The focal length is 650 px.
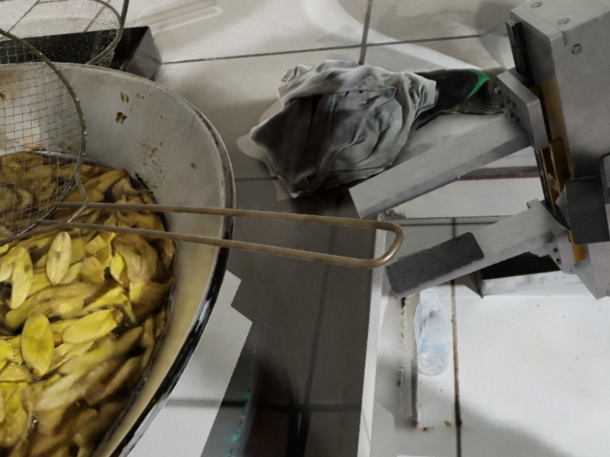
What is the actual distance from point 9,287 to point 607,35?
16.85 inches

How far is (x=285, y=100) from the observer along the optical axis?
84.1 cm

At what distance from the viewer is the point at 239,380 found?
59.8cm

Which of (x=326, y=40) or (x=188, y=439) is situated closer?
(x=188, y=439)

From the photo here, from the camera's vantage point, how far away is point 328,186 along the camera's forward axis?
2.460 ft

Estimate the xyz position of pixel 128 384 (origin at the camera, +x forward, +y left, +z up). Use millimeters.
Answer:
(422, 114, -101)

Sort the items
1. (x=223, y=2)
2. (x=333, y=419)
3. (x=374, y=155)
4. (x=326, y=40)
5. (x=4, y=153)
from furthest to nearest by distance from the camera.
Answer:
1. (x=223, y=2)
2. (x=326, y=40)
3. (x=374, y=155)
4. (x=4, y=153)
5. (x=333, y=419)

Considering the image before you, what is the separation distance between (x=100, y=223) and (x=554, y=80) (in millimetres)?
374

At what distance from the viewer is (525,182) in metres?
0.738

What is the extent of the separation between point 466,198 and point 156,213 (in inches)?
15.24

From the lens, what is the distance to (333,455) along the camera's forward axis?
1.732 ft

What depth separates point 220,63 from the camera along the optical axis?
1.046m

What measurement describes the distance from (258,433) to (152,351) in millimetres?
168

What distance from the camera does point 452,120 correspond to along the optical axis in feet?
2.706

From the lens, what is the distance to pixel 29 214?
0.545 meters

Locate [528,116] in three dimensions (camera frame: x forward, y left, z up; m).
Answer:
(0.295, -0.102, 0.051)

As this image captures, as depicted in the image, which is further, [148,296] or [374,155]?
[374,155]

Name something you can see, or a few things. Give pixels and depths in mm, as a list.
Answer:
- grey rag (372, 125): 795 mm
- clear plastic water bottle (435, 351): 1174 mm
